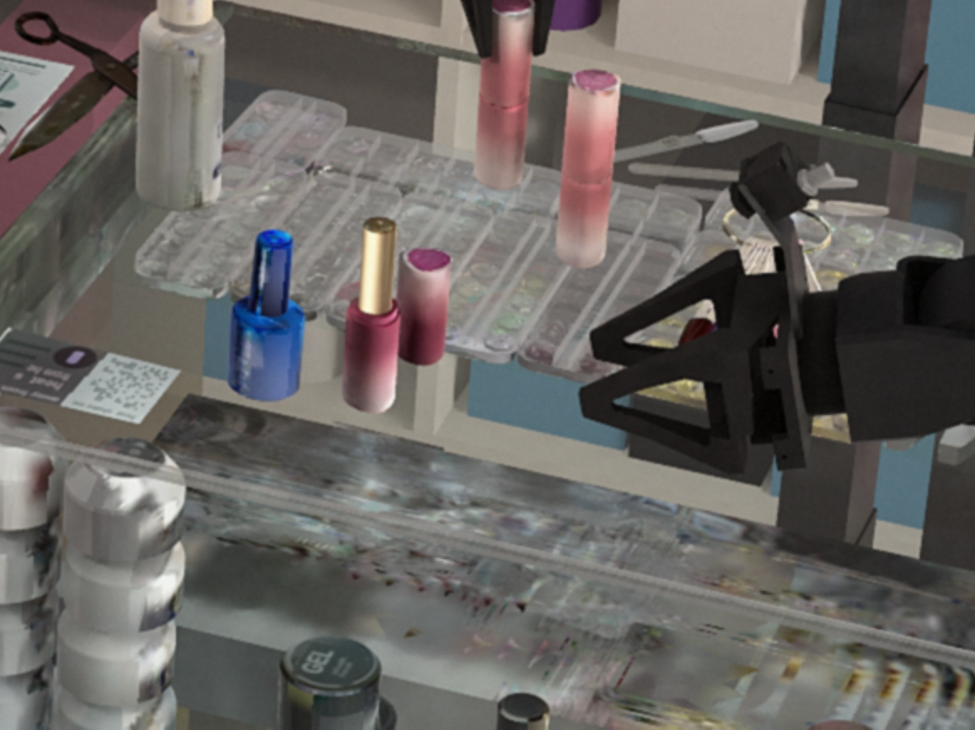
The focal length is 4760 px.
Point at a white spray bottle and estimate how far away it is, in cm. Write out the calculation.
Pixel: (185, 113)
Edge pixels: (137, 110), (222, 112)
Size in pixels = sqrt((222 - 137)^2 + (112 - 110)^2) = 85 px
Actual size: about 4.2 cm
Depth = focal length * actual size / size in pixels = 4760 * 4.2 / 85 = 235.2 cm
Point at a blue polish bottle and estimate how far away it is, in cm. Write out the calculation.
Pixel: (265, 370)
Edge pixels: (229, 347), (301, 352)
Size in pixels = sqrt((301 - 229)^2 + (352 - 347)^2) = 72 px
Actual size: about 3.3 cm
Depth = focal length * actual size / size in pixels = 4760 * 3.3 / 72 = 218.2 cm
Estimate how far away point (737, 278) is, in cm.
217.7
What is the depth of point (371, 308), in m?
2.192
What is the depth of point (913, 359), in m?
2.126
